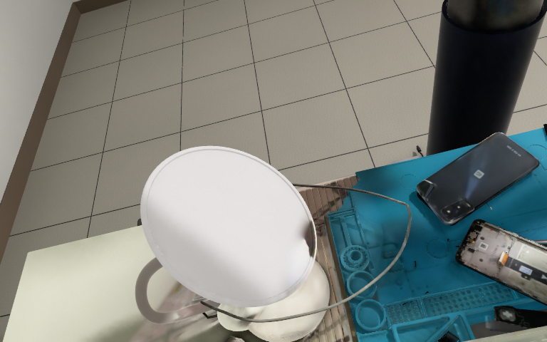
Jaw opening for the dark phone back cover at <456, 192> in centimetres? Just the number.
8.0
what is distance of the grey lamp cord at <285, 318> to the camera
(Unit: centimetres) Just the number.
50.0
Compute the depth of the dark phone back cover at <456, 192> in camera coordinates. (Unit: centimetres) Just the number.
58.5
